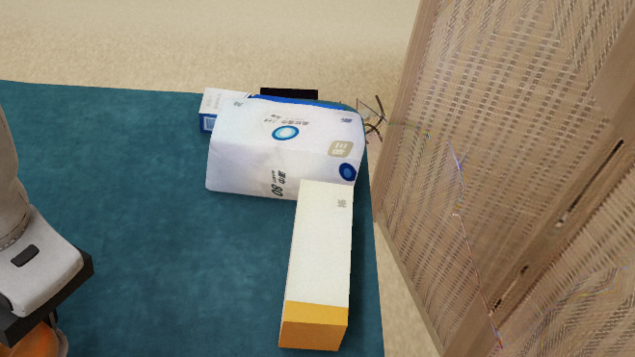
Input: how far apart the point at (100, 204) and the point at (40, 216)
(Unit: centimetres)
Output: 34.0
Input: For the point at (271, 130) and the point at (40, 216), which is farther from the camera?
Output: point at (271, 130)
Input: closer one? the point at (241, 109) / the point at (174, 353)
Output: point at (174, 353)
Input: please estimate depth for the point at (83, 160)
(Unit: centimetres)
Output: 87.7
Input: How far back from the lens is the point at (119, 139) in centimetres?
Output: 91.2
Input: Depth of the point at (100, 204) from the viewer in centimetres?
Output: 82.9
